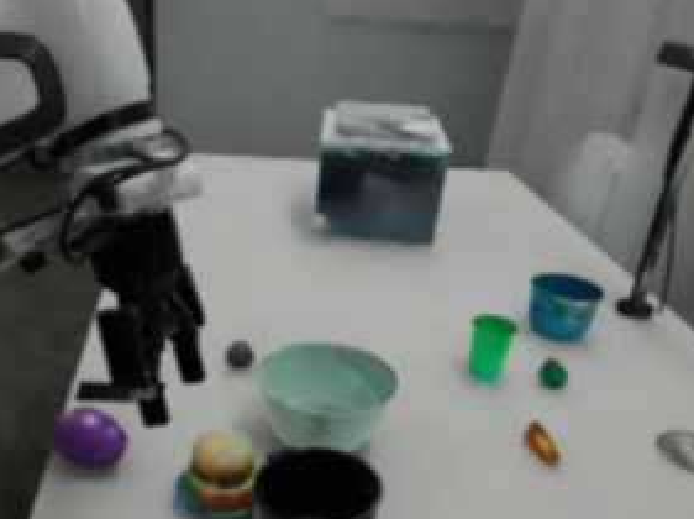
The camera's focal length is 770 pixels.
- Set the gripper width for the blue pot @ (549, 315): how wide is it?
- 0.097 metres
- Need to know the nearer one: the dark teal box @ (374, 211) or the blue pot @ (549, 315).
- The blue pot
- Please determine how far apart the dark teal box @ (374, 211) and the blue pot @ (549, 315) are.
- 0.447 metres
